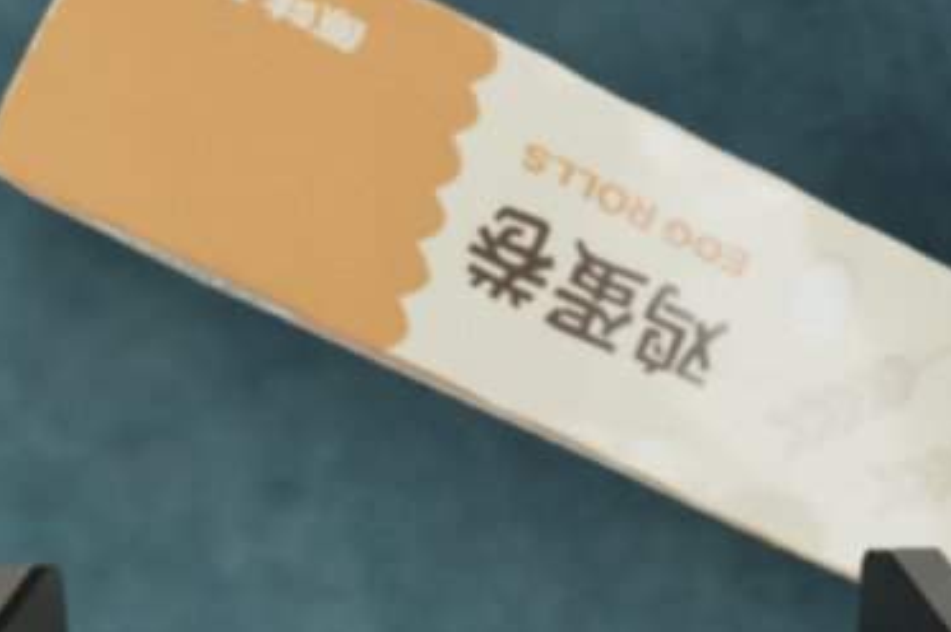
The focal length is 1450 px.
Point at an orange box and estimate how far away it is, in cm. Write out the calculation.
Position in the image: (460, 235)
Edge pixels: (594, 461), (744, 161)
Size in the image = √((744 − 594)² + (461 − 161)²) = 335 px
Real size ≈ 5.3 cm
Depth = focal length × real size / size in the image = 1450 × 5.3 / 335 = 22.9 cm
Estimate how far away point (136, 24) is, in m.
0.209
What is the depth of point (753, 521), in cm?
23.0
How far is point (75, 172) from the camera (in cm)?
20.6
